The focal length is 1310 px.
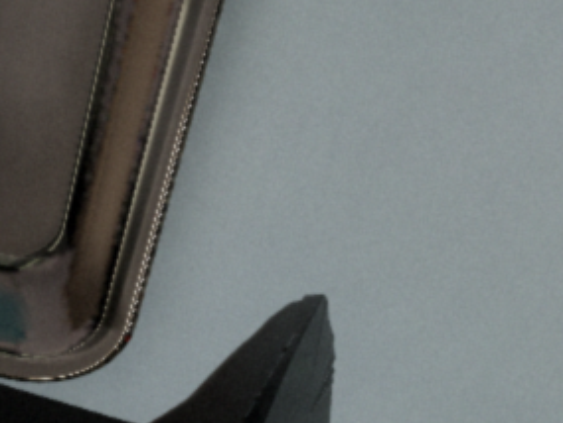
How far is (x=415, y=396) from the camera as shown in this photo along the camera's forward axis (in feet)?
1.031

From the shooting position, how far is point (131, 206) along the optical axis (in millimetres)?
263

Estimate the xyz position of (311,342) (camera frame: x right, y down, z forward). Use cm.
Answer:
(0.3, 1.4, 14.0)

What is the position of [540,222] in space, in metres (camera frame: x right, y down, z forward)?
(0.055, 0.003, 0.278)

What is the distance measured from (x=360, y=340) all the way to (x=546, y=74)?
0.272 feet

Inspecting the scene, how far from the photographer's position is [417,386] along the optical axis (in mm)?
312

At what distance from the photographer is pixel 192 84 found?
0.243 metres

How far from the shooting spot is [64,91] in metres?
0.268

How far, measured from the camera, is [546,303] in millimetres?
292

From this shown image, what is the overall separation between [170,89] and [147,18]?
14mm

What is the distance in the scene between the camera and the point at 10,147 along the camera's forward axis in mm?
278

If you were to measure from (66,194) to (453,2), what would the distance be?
0.093 m

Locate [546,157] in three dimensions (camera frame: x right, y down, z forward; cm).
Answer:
(5.4, -1.1, 26.7)

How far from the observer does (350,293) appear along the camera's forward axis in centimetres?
29.6

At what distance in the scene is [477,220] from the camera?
0.916 feet
